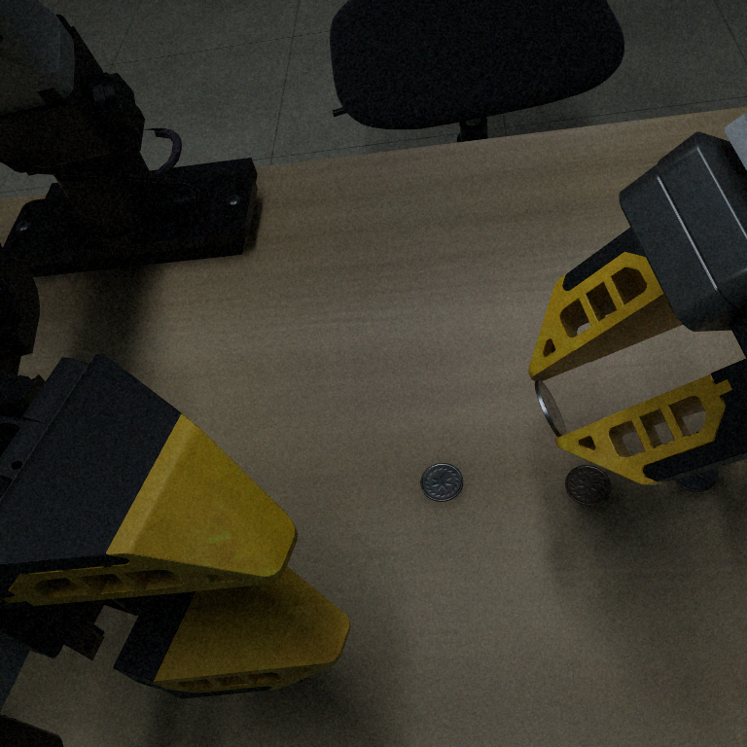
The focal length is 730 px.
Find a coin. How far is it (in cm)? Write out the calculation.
Position in the image: (597, 486)
Edge pixels: (565, 485), (611, 485)
Size in the image = 611 - 565 = 46 px
Real size ≈ 2.4 cm
Distance from the camera = focal length × real size / size in the image = 730 × 2.4 / 46 = 38.1 cm
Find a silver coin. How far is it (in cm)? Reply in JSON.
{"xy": [541, 393], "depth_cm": 26.9}
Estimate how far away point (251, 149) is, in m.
1.944
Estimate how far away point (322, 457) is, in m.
0.440
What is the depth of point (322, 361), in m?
0.485
